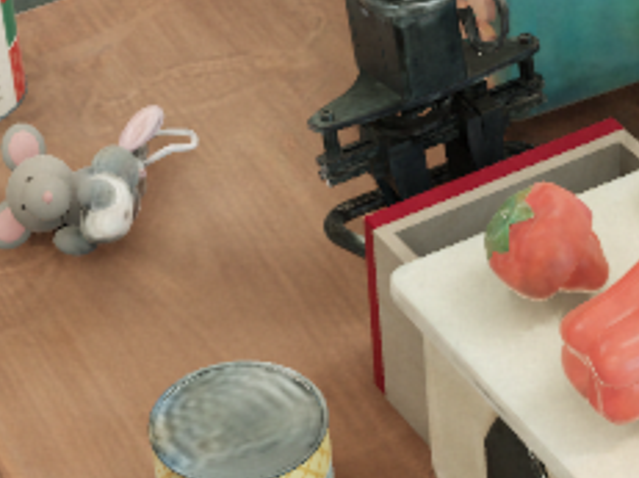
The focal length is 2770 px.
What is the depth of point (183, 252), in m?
1.17
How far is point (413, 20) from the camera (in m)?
1.06
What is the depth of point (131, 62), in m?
1.29
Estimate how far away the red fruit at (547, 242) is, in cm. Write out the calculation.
Real size ≈ 3.7 cm
Edges: (490, 262), (591, 228)
Size in the image = √((591 - 490)² + (262 - 228)²) = 107 px
Depth = focal length · real size / size in the image = 2770 · 3.7 / 107 = 95.8 cm
